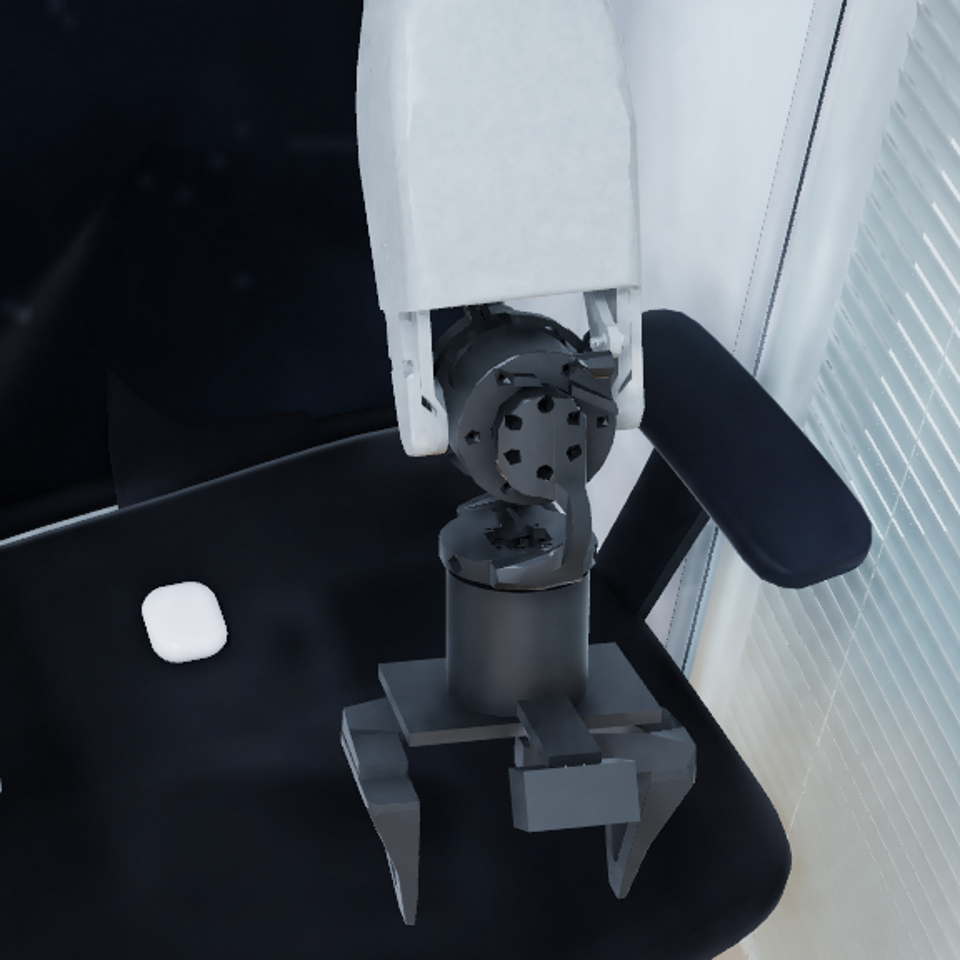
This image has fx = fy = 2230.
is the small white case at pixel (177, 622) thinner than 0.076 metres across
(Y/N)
Y.

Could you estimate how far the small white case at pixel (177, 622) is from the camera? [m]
~1.51 metres.

